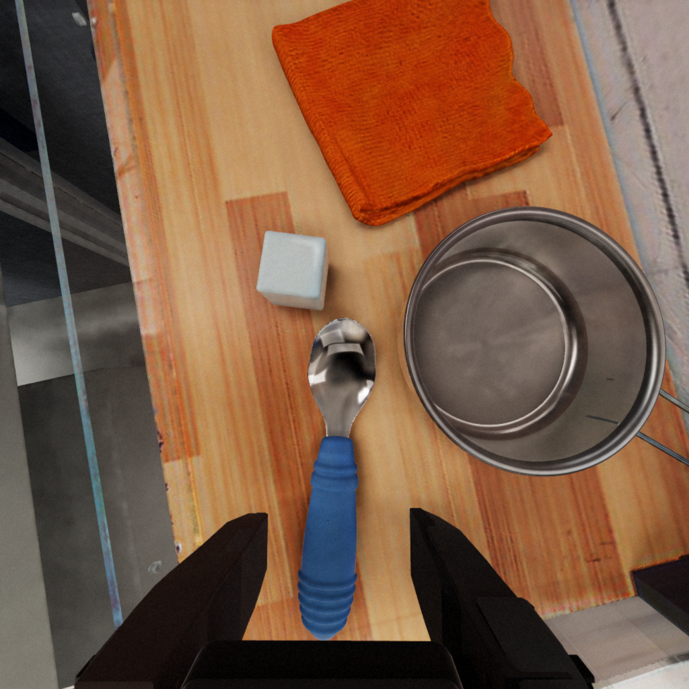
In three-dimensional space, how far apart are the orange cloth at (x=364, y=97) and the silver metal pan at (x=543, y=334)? 5.7 in
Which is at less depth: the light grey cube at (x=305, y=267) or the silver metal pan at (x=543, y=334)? The light grey cube
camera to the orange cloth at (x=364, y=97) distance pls 4.4 in
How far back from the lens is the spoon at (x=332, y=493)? 3.6 in
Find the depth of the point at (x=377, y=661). 0.9 in
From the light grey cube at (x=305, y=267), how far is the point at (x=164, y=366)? 3.2 in
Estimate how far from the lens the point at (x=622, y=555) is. 4.3 in
